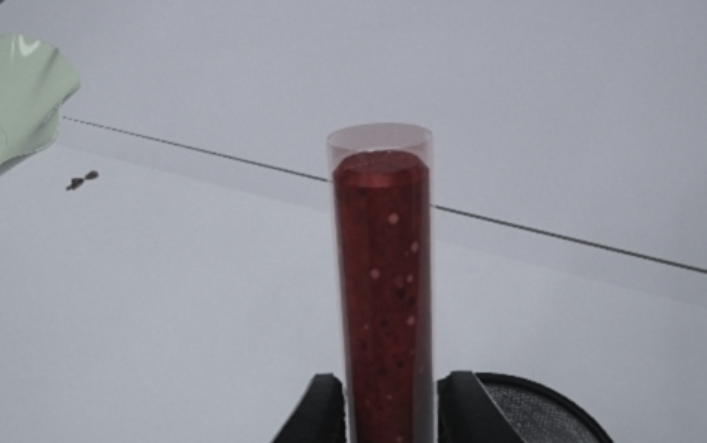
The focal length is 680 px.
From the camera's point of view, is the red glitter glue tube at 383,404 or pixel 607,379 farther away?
Pixel 607,379
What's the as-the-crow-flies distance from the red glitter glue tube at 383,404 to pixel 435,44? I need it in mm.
Approximately 504 mm
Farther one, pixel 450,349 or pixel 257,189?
Pixel 257,189
